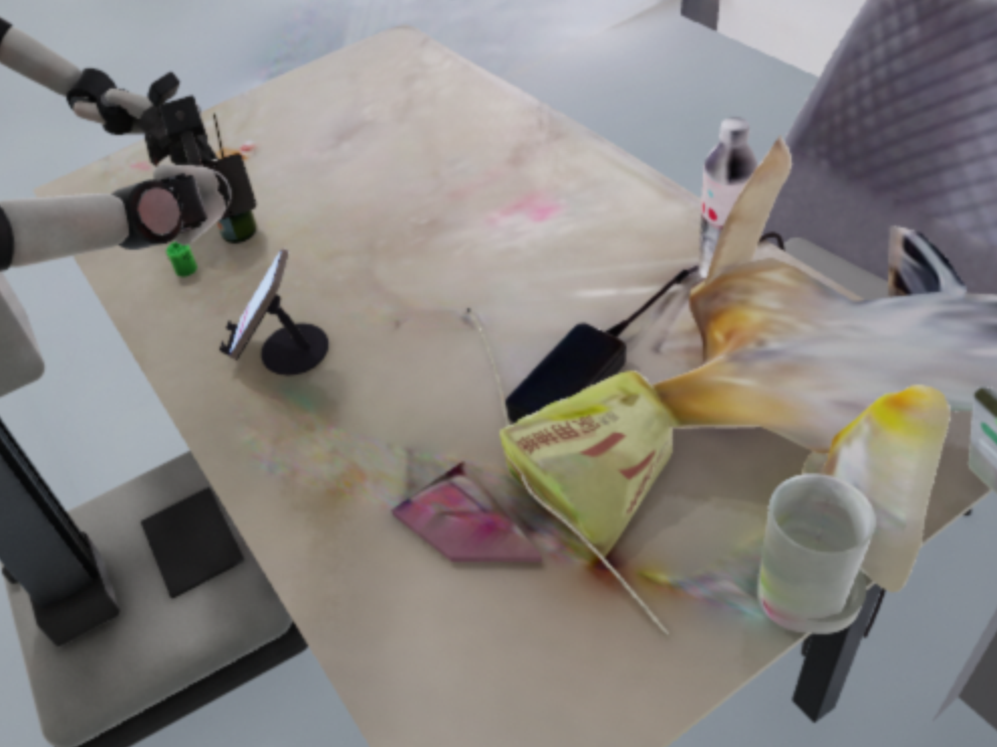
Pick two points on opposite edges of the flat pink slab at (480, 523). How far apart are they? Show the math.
Real size ≈ 8.8 cm
Opposite edges: (443, 554), (501, 506)
Apparent size = sqrt((501 - 443)^2 + (554 - 506)^2) = 75 px
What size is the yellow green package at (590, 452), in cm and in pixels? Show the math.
Real size ≈ 18.4 cm
Opposite edges: (541, 505), (652, 387)
Apparent size = sqrt((652 - 541)^2 + (505 - 387)^2) = 162 px
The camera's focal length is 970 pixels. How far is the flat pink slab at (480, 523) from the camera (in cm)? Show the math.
Depth = focal length * real size / apparent size = 970 * 8.8 / 75 = 113.8 cm
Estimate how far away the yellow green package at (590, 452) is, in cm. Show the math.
Depth = focal length * real size / apparent size = 970 * 18.4 / 162 = 110.2 cm
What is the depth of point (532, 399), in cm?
118.7
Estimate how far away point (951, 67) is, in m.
1.49
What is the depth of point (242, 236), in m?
1.54
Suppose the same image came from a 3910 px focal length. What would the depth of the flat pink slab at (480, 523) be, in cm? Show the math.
Depth = focal length * real size / apparent size = 3910 * 8.8 / 75 = 458.8 cm
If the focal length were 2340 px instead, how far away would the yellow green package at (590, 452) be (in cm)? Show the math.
Depth = focal length * real size / apparent size = 2340 * 18.4 / 162 = 265.8 cm
